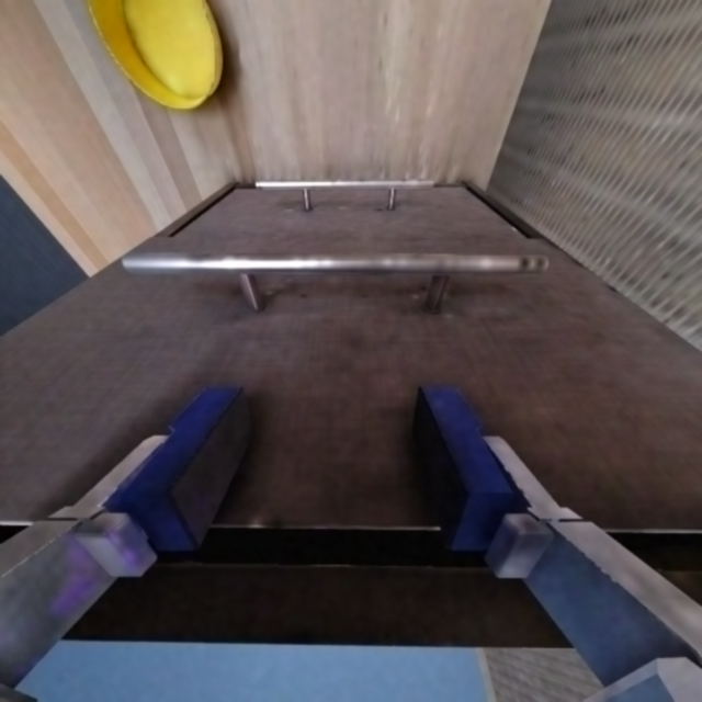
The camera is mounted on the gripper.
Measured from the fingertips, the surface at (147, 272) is 11.3 cm away.
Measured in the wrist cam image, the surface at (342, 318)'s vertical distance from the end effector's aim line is 1.2 cm up.
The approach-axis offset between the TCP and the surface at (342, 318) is 5.9 cm.
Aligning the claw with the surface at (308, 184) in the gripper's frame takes 4.0 cm to the left and 9.7 cm up.
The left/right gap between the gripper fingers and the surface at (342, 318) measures 0.2 cm to the right.
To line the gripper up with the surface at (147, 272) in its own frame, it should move 9.1 cm to the left and 3.5 cm up.
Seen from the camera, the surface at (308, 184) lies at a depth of 26.6 cm.
